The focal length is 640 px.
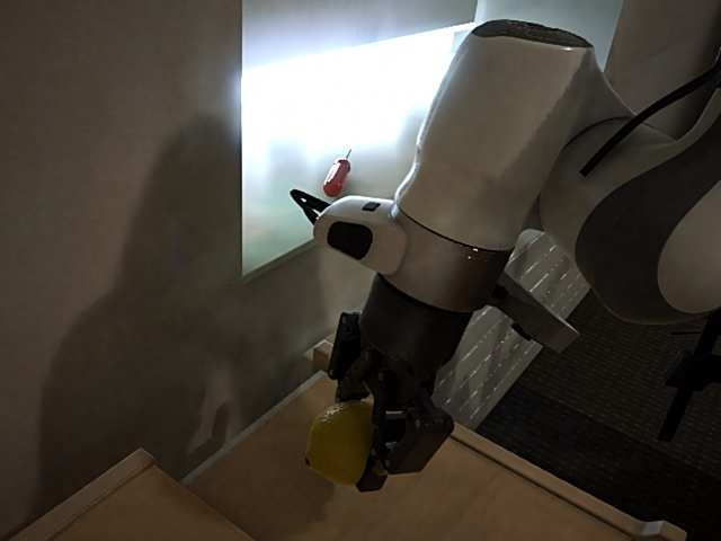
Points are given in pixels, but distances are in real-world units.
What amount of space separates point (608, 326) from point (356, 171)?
1.386 m

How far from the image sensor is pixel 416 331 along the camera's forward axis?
0.433 m

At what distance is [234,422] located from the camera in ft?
2.707

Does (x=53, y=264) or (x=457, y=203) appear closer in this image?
(x=457, y=203)

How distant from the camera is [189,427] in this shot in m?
0.749

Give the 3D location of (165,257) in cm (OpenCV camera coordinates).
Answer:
(-18.7, -1.2, 61.4)

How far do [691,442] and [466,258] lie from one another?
155.0 centimetres

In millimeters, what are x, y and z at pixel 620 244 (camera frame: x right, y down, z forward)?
(138, -14, 342)

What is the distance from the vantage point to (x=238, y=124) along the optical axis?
629 millimetres

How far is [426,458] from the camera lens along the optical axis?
1.503ft

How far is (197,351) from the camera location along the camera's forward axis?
708 mm

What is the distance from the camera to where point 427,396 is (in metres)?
0.454

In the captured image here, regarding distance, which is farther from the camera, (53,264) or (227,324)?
(227,324)

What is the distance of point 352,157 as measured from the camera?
1069mm

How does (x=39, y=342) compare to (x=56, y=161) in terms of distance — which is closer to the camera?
(x=56, y=161)

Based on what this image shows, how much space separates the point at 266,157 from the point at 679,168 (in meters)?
0.781

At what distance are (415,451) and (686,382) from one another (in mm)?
529
